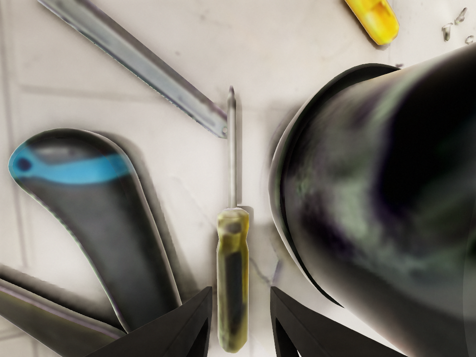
Q1. Work out how the tool tip must move in its own frame to touch the grey metal strip near x=141, y=67.
A. 5.3 cm to the left; 12.2 cm up; 1.1 cm forward
B. 5.3 cm to the left; 12.2 cm down; 1.1 cm forward
C. 5.3 cm to the right; 12.2 cm down; 1.1 cm forward
D. 5.3 cm to the right; 12.2 cm up; 1.1 cm forward
A1. A

Q2. Work out how the tool tip must move in its own frame to touch point x=291, y=124.
A. 3.0 cm to the left; 9.3 cm down; 2.0 cm forward
B. 3.0 cm to the right; 9.3 cm down; 2.0 cm forward
C. 3.0 cm to the right; 9.3 cm up; 2.0 cm forward
D. 3.0 cm to the left; 9.3 cm up; 2.0 cm forward
A2. C

Q3. Work out how the tool tip must move in its own frame to touch point x=297, y=164.
A. 3.0 cm to the left; 7.0 cm down; 0.8 cm forward
B. 3.0 cm to the left; 7.0 cm up; 0.8 cm forward
C. 3.0 cm to the right; 7.0 cm down; 0.8 cm forward
D. 3.0 cm to the right; 7.0 cm up; 0.8 cm forward
A3. D

Q4. Work out how the tool tip must move in its own frame to touch point x=246, y=247.
A. 0.3 cm to the right; 2.0 cm up; 1.6 cm forward
B. 0.3 cm to the right; 2.0 cm down; 1.6 cm forward
A4. A

Q5. How much do the fingers need to go left or right to get in line with the small yellow handled screwdriver near x=228, y=287 in centimetres?
A5. 0.7 cm to the left

